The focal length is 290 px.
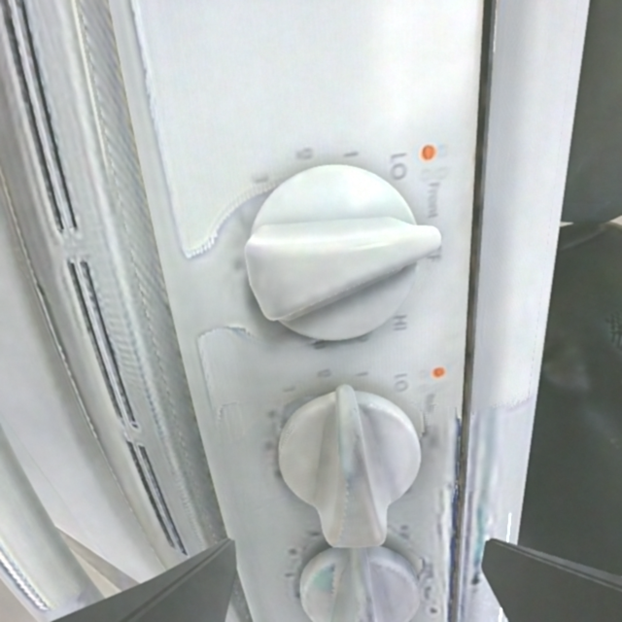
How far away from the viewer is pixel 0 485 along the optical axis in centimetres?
8.4

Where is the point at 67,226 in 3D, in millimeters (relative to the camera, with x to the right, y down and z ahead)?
(-96, -33, 113)

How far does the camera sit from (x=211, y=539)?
15.0 cm

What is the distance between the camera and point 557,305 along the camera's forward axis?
0.16 metres

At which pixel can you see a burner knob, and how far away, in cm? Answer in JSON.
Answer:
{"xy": [328, 224], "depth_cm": 7.6}

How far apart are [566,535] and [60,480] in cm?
32.7

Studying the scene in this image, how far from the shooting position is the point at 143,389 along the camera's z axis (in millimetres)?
122

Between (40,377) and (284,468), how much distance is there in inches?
6.35

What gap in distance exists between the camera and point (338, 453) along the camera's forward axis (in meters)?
0.08

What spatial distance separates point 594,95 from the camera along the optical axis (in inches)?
4.80

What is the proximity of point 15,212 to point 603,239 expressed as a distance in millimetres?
305

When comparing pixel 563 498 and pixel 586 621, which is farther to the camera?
pixel 563 498

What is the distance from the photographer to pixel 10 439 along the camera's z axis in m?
0.24

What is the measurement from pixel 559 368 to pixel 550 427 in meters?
0.03

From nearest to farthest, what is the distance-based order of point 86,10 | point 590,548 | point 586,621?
point 586,621 < point 86,10 < point 590,548

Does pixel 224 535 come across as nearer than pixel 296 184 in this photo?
No

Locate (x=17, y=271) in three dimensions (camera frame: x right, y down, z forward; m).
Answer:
(-0.144, -0.019, 0.140)

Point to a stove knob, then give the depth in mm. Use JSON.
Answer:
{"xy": [343, 479], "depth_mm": 80}

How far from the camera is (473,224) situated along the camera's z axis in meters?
0.09
